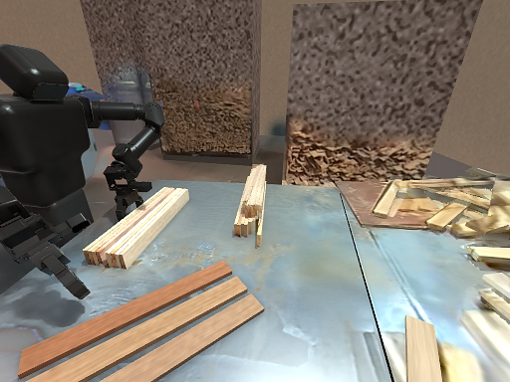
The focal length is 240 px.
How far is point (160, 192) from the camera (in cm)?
118.7
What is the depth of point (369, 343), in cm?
57.4
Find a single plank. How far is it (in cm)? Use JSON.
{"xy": [426, 359], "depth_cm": 52.9}
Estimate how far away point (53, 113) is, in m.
0.826
